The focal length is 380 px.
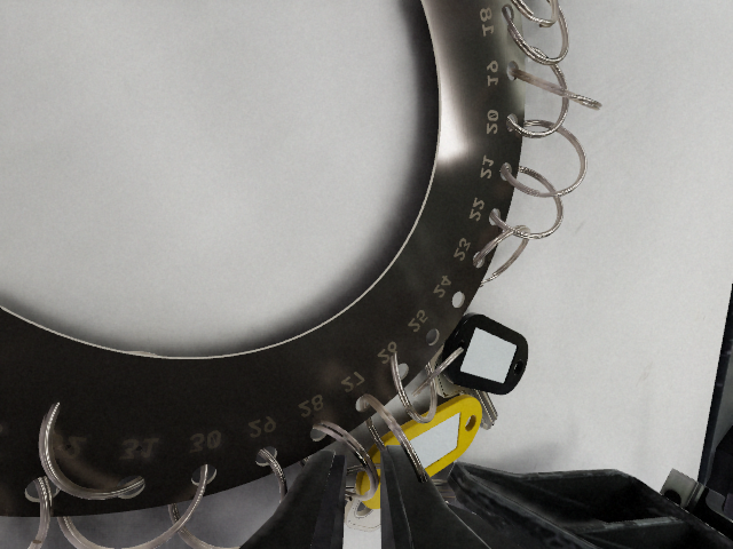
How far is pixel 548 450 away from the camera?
0.563 feet

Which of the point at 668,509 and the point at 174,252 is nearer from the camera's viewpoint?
the point at 174,252

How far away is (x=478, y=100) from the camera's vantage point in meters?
0.08

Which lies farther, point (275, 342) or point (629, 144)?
point (629, 144)

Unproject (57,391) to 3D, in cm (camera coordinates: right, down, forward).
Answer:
(-4.5, 1.7, 5.5)

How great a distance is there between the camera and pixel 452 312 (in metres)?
0.09

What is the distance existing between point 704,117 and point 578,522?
0.18 m

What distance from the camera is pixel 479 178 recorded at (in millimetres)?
89

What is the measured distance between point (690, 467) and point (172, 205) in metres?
0.47

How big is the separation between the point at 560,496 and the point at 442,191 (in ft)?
0.41

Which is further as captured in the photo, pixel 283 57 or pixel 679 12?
pixel 679 12

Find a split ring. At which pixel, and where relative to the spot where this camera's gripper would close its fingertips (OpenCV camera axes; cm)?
(370, 466), offset (0.2, -1.5, -1.0)

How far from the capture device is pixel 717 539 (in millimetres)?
119

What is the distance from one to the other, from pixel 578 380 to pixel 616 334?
3.1 centimetres

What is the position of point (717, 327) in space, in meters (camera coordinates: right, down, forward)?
(0.250, 0.038, 0.268)

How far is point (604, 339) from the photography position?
0.17 metres

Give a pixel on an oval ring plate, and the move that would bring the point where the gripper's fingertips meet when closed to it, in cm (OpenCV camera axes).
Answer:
[142, 421], offset (-3.6, -3.0, -2.6)

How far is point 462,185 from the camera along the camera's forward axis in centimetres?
8.7

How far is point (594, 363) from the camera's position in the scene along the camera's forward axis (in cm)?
17.4
